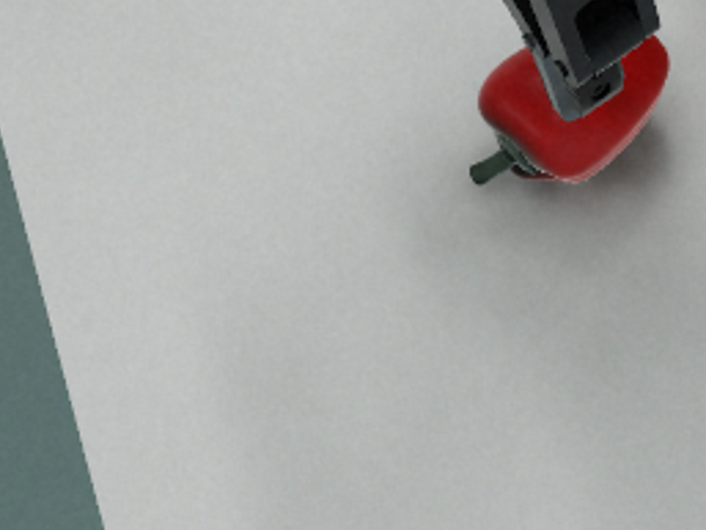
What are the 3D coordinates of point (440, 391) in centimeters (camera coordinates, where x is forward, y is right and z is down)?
(36.4, 3.5, 5.1)

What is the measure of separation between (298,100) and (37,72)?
190 mm

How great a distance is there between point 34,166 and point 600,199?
319 mm

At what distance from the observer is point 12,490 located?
1.52 metres

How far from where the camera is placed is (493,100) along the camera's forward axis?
343 mm

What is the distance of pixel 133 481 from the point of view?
0.41 meters

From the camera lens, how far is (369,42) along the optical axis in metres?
0.46

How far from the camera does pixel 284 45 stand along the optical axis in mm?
482

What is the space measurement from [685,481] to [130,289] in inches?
10.75

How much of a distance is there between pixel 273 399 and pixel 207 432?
3.4 cm

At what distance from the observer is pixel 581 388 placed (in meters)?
0.34

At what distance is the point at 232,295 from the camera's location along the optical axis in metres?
0.43

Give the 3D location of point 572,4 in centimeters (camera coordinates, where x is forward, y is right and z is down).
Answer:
(20.9, 5.0, -5.9)

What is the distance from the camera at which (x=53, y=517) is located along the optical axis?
1.47 m

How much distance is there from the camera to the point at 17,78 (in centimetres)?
56.3

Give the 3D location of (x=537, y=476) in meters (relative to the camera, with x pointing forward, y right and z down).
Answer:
(0.334, 0.068, 0.078)

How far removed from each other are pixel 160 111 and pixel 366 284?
6.82 inches
